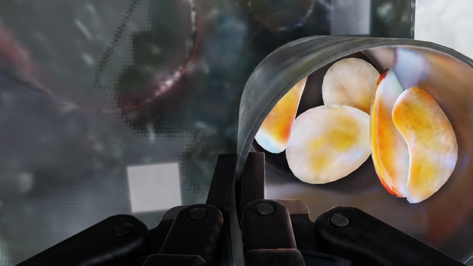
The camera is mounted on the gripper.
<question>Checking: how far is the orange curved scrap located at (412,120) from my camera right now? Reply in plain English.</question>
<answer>189 mm, roughly.</answer>
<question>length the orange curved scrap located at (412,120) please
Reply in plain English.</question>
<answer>44 mm end to end.</answer>
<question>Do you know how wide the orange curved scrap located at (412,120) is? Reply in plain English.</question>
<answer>Approximately 20 mm.</answer>
